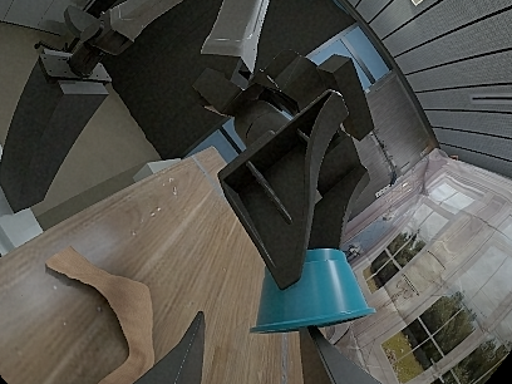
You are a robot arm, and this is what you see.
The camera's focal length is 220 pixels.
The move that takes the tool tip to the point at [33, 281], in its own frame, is 21 cm to the left, 3 cm down and 2 cm forward.
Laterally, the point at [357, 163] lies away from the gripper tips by 10 cm to the right.
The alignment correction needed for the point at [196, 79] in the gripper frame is 6 cm to the left and 18 cm up.
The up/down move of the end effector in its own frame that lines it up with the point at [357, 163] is 8 cm up.
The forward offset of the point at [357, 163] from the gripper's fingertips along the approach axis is 9 cm.
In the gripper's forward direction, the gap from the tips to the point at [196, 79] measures 15 cm.
